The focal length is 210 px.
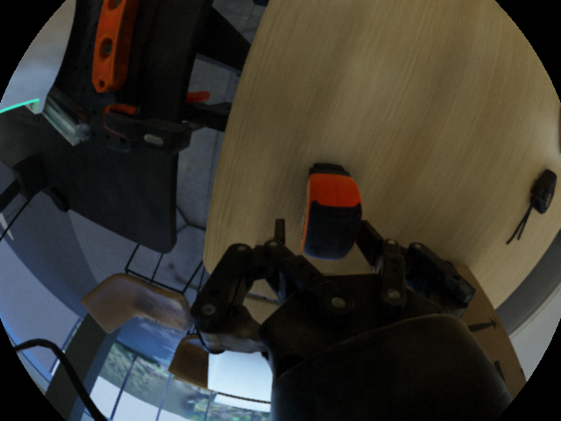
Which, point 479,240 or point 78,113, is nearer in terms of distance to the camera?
point 78,113

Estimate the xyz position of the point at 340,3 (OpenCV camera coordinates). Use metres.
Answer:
(0.055, -0.189, 0.116)

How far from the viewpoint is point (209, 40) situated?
24.7 cm

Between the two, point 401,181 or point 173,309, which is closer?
point 401,181

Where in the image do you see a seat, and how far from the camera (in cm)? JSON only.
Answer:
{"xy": [105, 308], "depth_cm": 75.2}

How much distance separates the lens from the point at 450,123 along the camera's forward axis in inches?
6.29

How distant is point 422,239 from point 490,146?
0.166 m

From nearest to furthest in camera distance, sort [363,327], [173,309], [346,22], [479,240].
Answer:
[363,327] < [346,22] < [479,240] < [173,309]

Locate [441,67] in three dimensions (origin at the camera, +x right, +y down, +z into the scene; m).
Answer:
(0.166, -0.148, 0.130)

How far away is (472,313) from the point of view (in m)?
0.161

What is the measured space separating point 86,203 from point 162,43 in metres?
0.264

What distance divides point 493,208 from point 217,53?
1.784ft

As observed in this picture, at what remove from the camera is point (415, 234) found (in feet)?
0.781

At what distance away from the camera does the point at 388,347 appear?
0.110 feet

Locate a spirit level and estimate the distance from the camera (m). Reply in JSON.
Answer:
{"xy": [109, 76], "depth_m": 0.109}

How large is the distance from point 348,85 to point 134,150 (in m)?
0.226

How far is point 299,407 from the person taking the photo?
0.103 ft

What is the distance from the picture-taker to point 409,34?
4.74 inches

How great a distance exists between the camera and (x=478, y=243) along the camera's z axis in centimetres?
23.9
